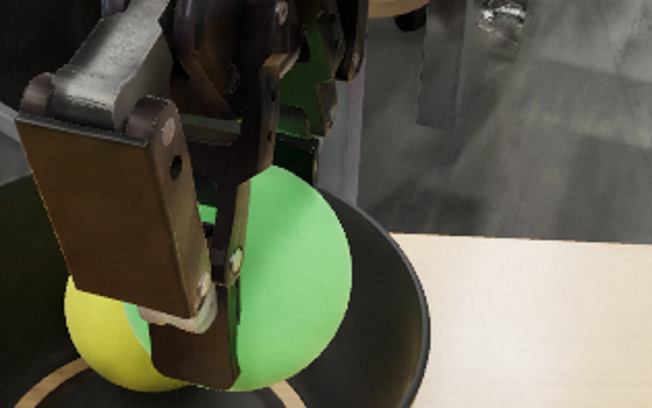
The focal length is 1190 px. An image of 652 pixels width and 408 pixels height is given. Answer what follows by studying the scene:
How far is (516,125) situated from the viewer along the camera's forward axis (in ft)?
7.272

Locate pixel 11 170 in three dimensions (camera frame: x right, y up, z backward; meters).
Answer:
(-0.365, 0.039, -1.404)

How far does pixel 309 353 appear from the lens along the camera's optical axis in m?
0.304

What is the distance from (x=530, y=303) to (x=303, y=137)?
186 millimetres

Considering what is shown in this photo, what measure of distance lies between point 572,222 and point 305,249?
1737 mm

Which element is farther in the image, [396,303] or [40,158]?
[396,303]

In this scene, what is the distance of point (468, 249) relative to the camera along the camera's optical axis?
498 millimetres

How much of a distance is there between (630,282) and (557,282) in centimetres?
3.0

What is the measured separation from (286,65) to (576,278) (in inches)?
9.64

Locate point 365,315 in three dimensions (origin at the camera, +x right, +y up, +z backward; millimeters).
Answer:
(14, -38, -411)

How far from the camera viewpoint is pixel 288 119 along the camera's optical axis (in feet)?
1.030

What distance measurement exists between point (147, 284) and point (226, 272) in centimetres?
2.7

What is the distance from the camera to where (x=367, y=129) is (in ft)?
7.148

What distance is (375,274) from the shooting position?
40.6cm

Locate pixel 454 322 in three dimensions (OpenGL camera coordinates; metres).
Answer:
(0.050, -0.045, -0.461)

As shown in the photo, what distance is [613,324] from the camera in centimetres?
46.5

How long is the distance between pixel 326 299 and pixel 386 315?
104 millimetres

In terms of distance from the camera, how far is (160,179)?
0.216 m

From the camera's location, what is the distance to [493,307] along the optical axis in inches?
18.46
